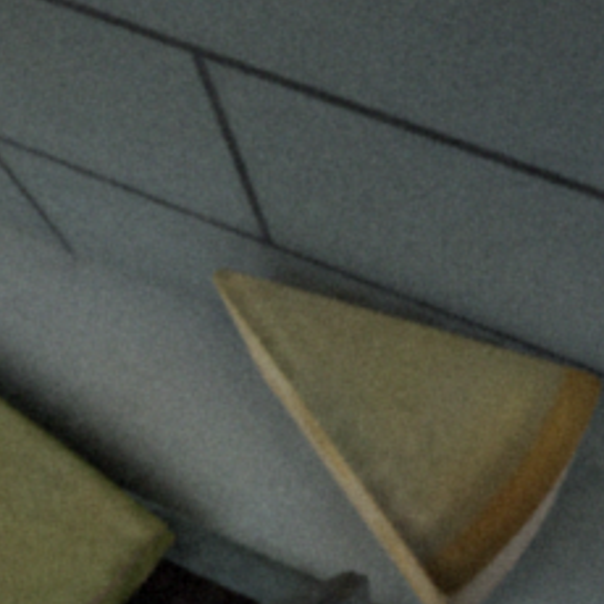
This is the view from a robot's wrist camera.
Operator: Which is further off, the cheese wedge at 418,410 or point 190,466?
Robot: Point 190,466
Operator: the depth at point 371,256?
Robot: About 12 cm
Operator: So how far away from us is point 290,460 in this picture?
Robot: About 15 cm
Operator: What's the range from the camera to point 565,82?
Robot: About 7 cm
Operator: Which of these is closer to the viewer: point 98,53 or point 479,95?
Robot: Point 479,95
Operator: How far is it from point 290,460 over to the cheese wedge at 418,410?
Robot: About 4 cm
Operator: Please determine how far apart point 371,256 and point 565,82 are.
Robot: About 5 cm
Operator: How far from point 479,95 is point 177,27?
Robot: About 3 cm
